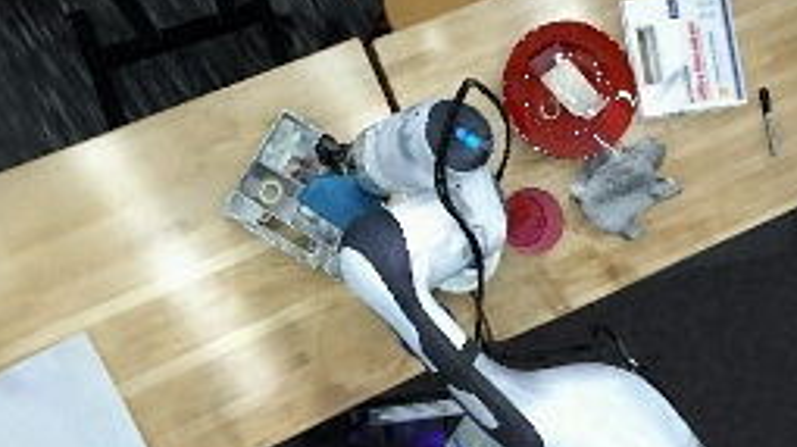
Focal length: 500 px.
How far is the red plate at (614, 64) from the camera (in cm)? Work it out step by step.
Actual size ≈ 25.5 cm
Edges: (520, 40), (618, 138)
Size in pixels = √((618 - 520)² + (138 - 40)²) = 139 px
Depth = focal length × actual size / size in pixels = 500 × 25.5 / 139 = 91.7 cm
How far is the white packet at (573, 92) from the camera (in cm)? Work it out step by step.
Actual size ≈ 14.5 cm
Edges: (543, 53), (590, 115)
Size in pixels = √((590 - 543)² + (115 - 53)²) = 78 px
Depth = focal length × actual size / size in pixels = 500 × 14.5 / 78 = 92.9 cm
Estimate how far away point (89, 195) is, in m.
0.837
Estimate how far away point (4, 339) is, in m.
0.812
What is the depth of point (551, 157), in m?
0.929
